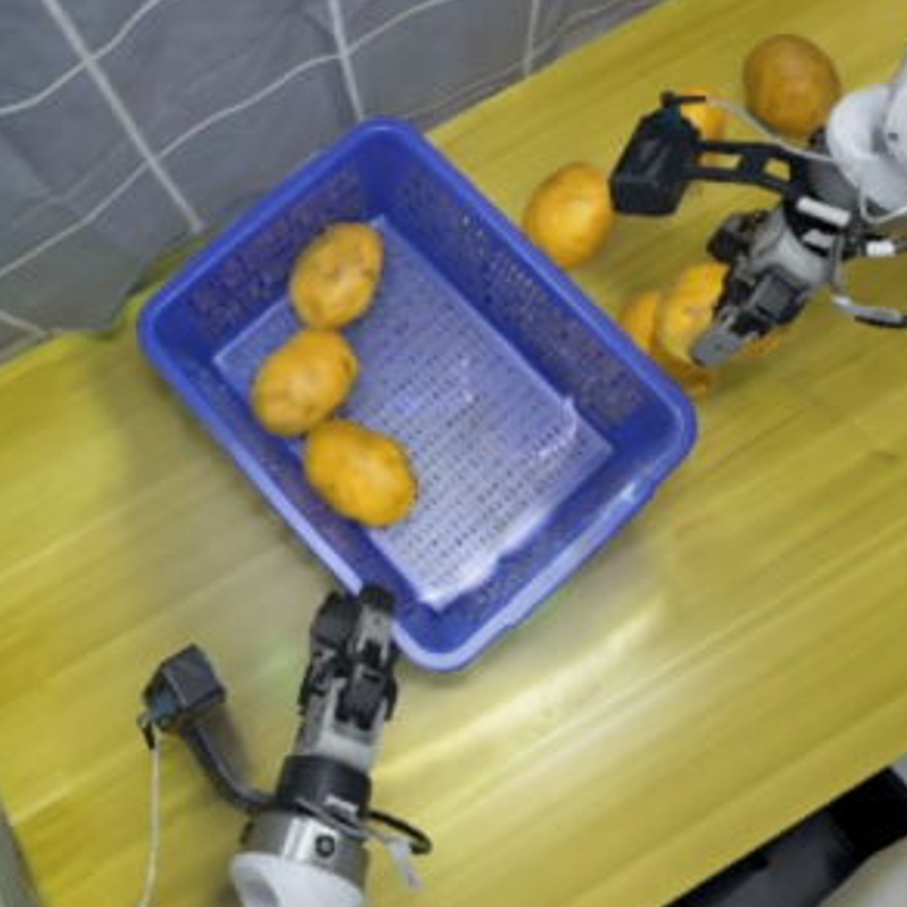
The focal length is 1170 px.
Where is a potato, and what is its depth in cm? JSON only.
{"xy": [338, 459], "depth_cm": 85.6}
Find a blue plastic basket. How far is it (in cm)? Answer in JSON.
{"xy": [657, 434], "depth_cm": 83.7}
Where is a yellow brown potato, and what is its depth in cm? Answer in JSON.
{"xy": [775, 94], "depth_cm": 92.5}
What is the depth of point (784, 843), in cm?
126.2
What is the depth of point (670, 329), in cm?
77.2
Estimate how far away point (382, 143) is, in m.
0.89
